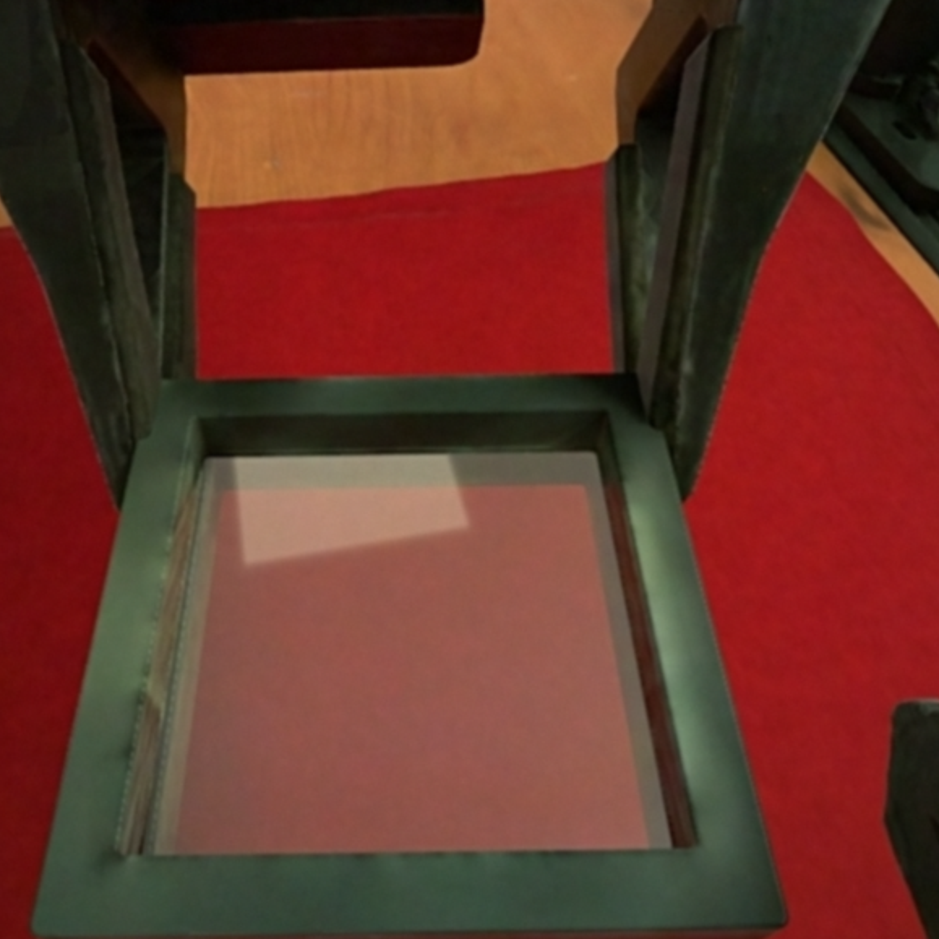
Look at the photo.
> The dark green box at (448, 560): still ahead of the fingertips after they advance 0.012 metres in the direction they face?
yes
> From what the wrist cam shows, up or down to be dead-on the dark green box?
up
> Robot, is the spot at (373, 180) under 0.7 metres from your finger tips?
yes
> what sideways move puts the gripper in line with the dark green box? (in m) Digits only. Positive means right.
+0.004
